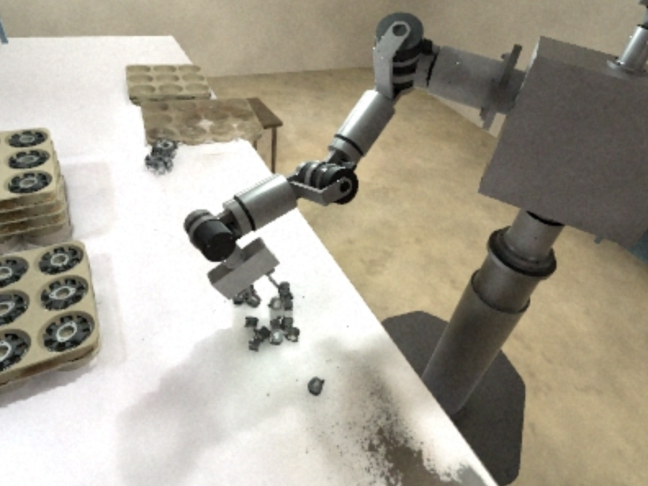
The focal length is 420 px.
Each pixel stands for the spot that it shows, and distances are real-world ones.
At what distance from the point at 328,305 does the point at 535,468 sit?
1.239m

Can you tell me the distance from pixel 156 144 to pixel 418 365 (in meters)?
1.265

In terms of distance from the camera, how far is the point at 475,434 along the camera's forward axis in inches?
54.54

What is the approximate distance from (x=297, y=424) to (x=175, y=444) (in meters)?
0.239

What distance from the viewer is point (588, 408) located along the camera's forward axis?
6.298ft

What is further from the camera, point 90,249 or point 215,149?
point 215,149

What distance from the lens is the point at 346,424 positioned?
0.944 meters

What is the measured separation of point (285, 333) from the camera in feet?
3.470

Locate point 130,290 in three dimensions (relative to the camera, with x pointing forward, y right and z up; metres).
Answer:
(1.134, -0.496, -0.114)

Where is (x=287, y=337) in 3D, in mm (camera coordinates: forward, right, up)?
(1070, -86, -227)

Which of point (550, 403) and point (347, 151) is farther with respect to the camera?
point (550, 403)

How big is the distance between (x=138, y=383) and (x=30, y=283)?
0.356 meters

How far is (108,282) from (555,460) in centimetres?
180.6

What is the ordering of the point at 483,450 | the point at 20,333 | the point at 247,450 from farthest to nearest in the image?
the point at 483,450 > the point at 20,333 > the point at 247,450

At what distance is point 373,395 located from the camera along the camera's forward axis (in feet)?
3.272

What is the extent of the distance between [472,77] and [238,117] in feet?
4.276

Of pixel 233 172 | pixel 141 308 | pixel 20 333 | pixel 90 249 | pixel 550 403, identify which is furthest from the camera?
pixel 550 403

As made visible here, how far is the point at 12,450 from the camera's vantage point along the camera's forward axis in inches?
33.57

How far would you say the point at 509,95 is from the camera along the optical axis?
75.2 centimetres

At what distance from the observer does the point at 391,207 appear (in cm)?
284.1

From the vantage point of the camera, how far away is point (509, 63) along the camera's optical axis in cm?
70.9

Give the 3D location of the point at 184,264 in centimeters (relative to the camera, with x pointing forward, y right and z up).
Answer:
(121.6, -38.8, -5.1)
